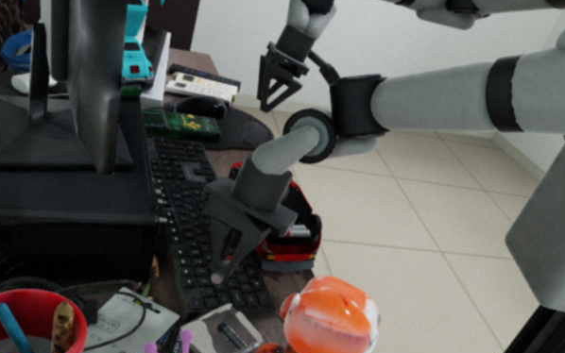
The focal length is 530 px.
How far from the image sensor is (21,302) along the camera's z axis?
0.454 metres

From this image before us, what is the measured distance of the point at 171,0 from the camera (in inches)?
56.83

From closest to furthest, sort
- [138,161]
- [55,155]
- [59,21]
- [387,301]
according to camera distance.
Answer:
[59,21], [55,155], [138,161], [387,301]

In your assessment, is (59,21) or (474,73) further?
(59,21)

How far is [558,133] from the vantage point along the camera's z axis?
409mm

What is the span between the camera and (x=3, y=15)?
3.350 feet

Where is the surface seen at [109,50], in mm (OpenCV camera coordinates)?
(-158, -115, 480)

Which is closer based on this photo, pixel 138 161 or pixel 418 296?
pixel 138 161

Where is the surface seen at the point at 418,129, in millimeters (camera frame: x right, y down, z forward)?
(129, -45, 499)

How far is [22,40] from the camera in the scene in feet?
3.378

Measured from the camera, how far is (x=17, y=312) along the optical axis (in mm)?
458

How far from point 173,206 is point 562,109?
59.2 cm

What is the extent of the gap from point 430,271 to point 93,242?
180.7 centimetres

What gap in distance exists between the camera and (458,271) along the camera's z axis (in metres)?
2.263

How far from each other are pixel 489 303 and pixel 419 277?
306 mm

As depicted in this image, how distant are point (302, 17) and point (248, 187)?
0.412m

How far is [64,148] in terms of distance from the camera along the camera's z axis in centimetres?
70.2
